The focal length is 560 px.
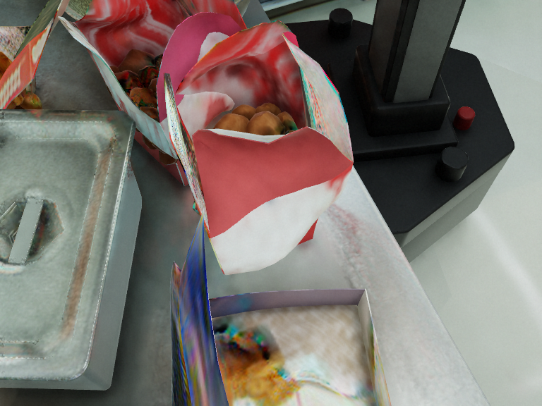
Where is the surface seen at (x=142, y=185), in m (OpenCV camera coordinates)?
(-0.108, -0.015, 0.471)

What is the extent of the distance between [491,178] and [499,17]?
78.4cm

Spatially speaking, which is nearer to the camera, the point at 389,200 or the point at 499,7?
the point at 389,200

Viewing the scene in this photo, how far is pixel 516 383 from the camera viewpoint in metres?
1.174

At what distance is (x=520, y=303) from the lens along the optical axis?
1263mm

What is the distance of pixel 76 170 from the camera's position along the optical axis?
0.358 metres

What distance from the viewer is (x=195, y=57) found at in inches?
14.24

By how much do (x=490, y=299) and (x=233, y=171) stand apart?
3.636ft

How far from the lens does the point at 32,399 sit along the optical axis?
38.3 cm

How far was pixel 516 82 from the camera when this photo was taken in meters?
1.599

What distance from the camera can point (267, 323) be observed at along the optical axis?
36.6 cm

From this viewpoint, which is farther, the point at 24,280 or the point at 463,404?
the point at 463,404

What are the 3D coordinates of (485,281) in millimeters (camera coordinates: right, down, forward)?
(496, 182, 1292)

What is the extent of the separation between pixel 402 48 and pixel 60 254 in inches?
29.45

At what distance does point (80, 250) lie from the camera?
0.328 m

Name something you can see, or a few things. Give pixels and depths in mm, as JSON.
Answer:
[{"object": "steel pan", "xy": [124, 254], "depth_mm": 396}, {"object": "meal box", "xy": [202, 378], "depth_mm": 248}, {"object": "white red paper box", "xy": [275, 215], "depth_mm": 337}]

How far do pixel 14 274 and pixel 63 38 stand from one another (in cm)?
32.3

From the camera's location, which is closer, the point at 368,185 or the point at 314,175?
the point at 314,175
